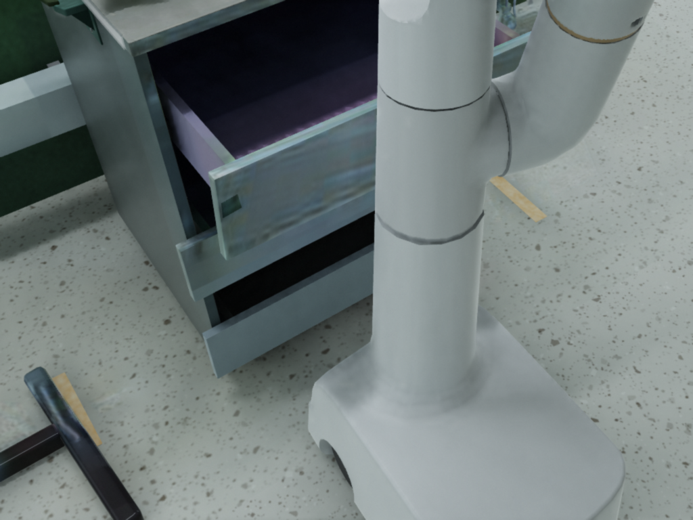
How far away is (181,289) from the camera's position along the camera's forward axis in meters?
1.728

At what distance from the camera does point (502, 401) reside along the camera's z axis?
4.498 ft

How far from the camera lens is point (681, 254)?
1948 millimetres

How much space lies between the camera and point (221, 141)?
1.309m

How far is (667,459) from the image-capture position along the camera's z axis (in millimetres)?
1589

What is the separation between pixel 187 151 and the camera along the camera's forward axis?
1.272 meters

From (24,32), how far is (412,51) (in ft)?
4.164

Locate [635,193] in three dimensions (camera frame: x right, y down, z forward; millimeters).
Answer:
(750, -173, 2098)

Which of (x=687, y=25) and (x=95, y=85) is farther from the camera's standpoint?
(x=687, y=25)

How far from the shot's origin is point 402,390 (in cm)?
135.5

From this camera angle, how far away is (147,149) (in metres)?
1.359

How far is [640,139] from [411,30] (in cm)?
154.6

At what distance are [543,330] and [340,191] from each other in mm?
787

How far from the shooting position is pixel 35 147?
6.682 ft

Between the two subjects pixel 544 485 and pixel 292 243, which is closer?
pixel 544 485

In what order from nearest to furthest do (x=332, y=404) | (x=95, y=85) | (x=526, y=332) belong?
(x=332, y=404), (x=95, y=85), (x=526, y=332)

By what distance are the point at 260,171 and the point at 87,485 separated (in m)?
0.862

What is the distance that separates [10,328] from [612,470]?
1372mm

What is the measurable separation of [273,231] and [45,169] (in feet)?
3.724

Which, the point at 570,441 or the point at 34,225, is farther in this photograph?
the point at 34,225

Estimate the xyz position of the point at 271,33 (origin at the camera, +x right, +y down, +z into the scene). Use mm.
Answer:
(-142, -425, 1520)

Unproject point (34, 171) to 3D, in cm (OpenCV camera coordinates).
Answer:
(-80.0, -22.7, 207.9)

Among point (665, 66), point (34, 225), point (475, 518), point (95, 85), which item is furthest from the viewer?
point (665, 66)
